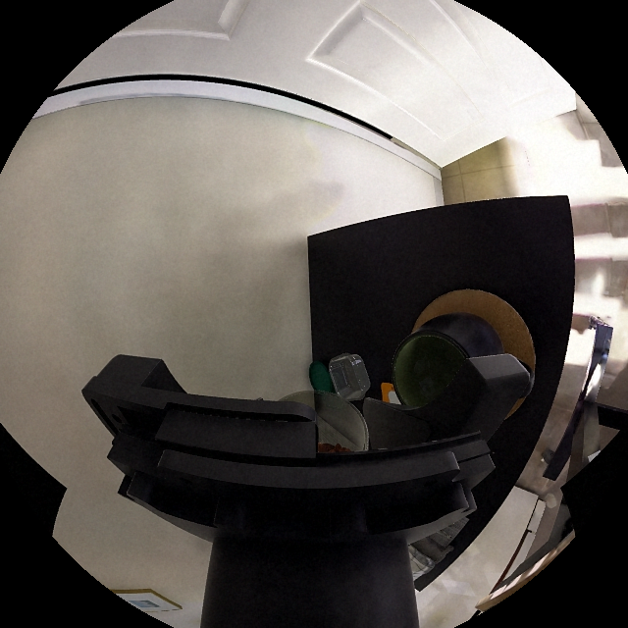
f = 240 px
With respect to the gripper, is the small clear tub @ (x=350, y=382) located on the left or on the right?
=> right
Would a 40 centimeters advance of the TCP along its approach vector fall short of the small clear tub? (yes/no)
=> no
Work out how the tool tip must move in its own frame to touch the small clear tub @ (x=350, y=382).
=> right: 7.6 centimeters, down: 20.7 centimeters, forward: 23.1 centimeters
